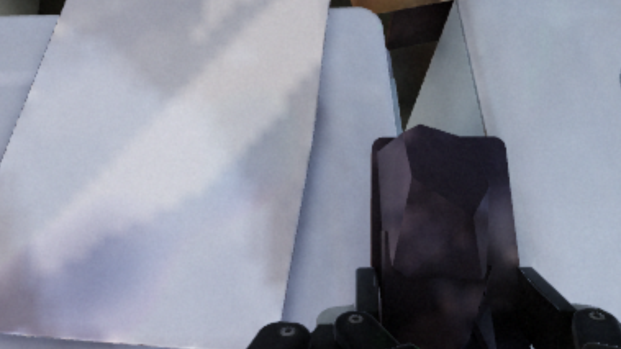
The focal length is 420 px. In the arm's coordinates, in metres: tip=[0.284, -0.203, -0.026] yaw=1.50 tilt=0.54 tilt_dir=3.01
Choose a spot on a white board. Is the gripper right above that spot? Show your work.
White board: pixel (97, 187)
Where the gripper would land: (415, 295)
Error right in the image ≈ -0.164 m
Error up in the image ≈ 0.056 m
Image right, in the arm's axes = (cos(yaw), sin(yaw)) = (cos(1.50), sin(1.50)) = (0.071, 0.997)
Image up, in the arm's axes = (-sin(yaw), cos(yaw)) = (-0.997, 0.071)
Move = error right · image right + error up · image up = -0.164 · (0.071, 0.997) + 0.056 · (-0.997, 0.071) = (-0.067, -0.160) m
Target = tip + move = (0.284, -0.203) + (-0.067, -0.160) = (0.217, -0.363) m
Distance to move = √((-0.067)² + (-0.160)²) = 0.173 m
Lined up (within 0.02 m)? 0.173 ≥ 0.02, so no
